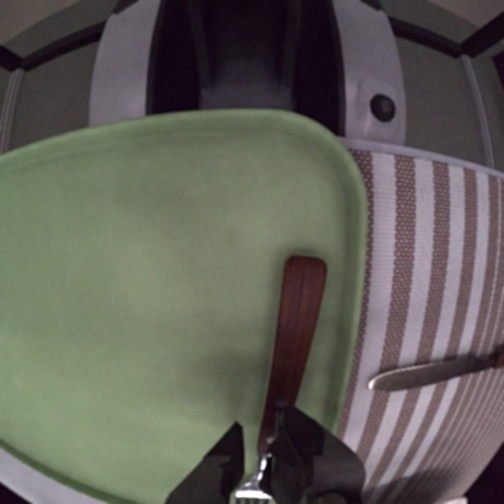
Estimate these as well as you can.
Compared with the fingertips, the table knife sits off to the side by 8.4cm to the right.
In the gripper's frame, the table knife sits relative to its pointing line, up or down, at 1.7cm up.
Comparing distances from the fingertips to pixel [339, 294] and to pixel [479, 343], the shorter one belongs to pixel [339, 294].
